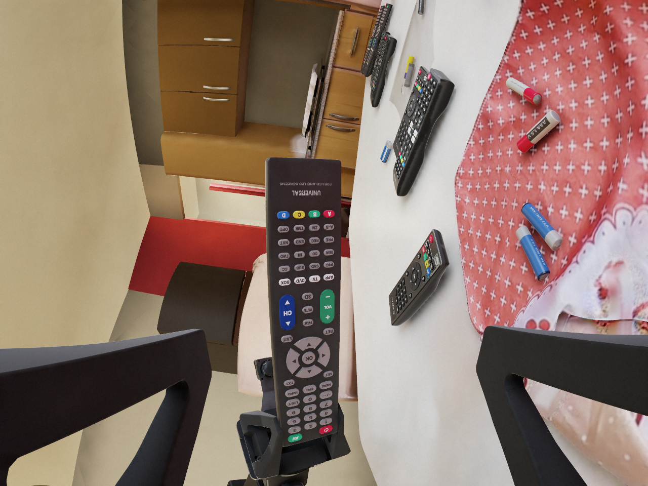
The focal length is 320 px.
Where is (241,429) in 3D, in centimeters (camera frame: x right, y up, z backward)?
(-8.3, -18.6, -27.1)

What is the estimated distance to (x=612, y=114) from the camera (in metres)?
0.12

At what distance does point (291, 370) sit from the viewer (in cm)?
20.3

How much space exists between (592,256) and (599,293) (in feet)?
0.07

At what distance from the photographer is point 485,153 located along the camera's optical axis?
0.26m

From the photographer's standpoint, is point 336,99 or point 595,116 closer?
point 595,116

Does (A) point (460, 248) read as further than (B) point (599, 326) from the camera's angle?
Yes

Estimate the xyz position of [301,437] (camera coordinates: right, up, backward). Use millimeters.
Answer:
(-18, -152, -215)

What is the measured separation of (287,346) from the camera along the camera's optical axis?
0.657ft

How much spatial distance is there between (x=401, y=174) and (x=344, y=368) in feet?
1.38

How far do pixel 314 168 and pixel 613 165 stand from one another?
179mm

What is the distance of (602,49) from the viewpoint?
111mm

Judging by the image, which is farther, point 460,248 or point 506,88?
point 460,248

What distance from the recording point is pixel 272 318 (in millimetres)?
193

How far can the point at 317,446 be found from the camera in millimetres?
264

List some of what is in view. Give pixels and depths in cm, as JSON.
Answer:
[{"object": "long black remote", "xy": [298, 406], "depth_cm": 21.1}, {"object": "short black remote", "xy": [427, 268], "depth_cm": 32.1}, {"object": "drawer", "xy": [353, 20], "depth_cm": 143.6}]

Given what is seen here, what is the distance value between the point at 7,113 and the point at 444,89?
1943 mm

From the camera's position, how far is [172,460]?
48 millimetres
